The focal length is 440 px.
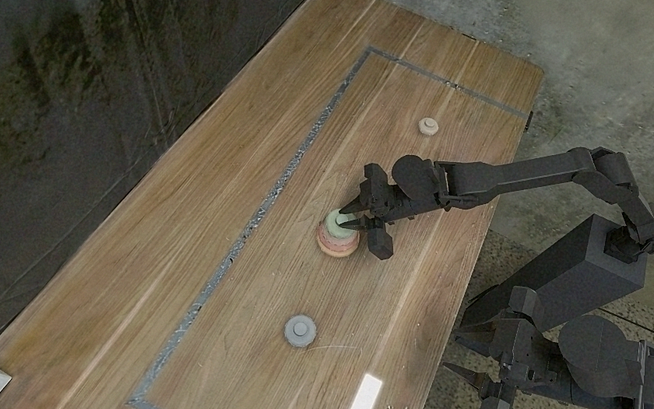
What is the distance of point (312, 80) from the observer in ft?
3.845

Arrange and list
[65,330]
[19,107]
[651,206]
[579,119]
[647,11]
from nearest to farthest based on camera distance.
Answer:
[19,107] → [65,330] → [651,206] → [647,11] → [579,119]

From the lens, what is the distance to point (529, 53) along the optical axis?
50.72 inches

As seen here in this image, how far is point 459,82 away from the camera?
1.225 meters

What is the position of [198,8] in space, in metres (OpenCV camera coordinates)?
(-0.249, -0.381, 0.867)

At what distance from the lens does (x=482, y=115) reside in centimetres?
117.1

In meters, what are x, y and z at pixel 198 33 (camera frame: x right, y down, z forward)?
(-0.262, -0.347, 0.905)

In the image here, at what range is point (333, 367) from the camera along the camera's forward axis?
81.9cm

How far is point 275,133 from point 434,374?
0.647m

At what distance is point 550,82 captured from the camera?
1327 mm

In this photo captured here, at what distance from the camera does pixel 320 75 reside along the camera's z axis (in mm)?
1183

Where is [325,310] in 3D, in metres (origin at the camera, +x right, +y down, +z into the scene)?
(-0.002, 0.212, 0.870)

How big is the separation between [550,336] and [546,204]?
554 mm

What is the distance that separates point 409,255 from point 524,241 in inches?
48.89

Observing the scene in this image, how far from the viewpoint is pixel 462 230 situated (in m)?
0.989

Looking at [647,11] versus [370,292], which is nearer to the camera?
[370,292]

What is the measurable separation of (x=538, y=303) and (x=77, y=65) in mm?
731

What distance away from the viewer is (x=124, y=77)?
769 millimetres

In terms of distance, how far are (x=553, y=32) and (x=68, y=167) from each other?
1.238 m

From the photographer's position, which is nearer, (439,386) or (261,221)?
(261,221)

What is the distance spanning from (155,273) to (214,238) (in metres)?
0.131

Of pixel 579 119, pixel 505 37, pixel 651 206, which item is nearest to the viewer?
pixel 651 206

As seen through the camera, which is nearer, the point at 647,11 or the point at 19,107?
the point at 19,107
